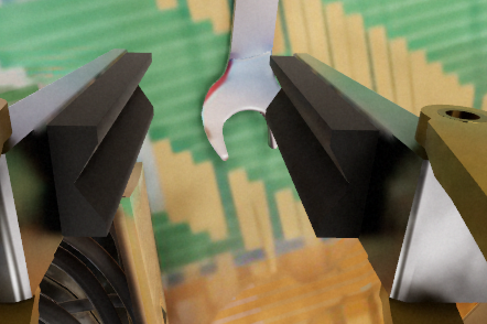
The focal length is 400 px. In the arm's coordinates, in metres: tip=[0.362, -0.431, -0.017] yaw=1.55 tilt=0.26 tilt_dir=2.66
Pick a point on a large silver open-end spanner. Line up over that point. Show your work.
Large silver open-end spanner: at (251, 57)
Where the gripper would land: (190, 84)
Gap right in the picture ≈ 0.030 m
Gap up in the picture ≈ 0.014 m
Picture right, in the arm's axes = (cos(yaw), sin(yaw)) = (cos(1.55), sin(1.55)) = (0.021, 1.000)
Picture up, in the arm's axes = (-sin(yaw), cos(yaw)) = (-1.000, 0.021)
Move = gap right * picture right + gap up * picture up = 0.030 * (0.021, 1.000) + 0.014 * (-1.000, 0.021) = (-0.013, 0.030) m
Goal = tip + move = (0.362, -0.431) + (-0.013, 0.030) = (0.349, -0.401) m
Distance to move = sqrt((-0.013)^2 + 0.030^2) = 0.033 m
Already lined up (within 0.02 m)? 0.033 >= 0.02, so no
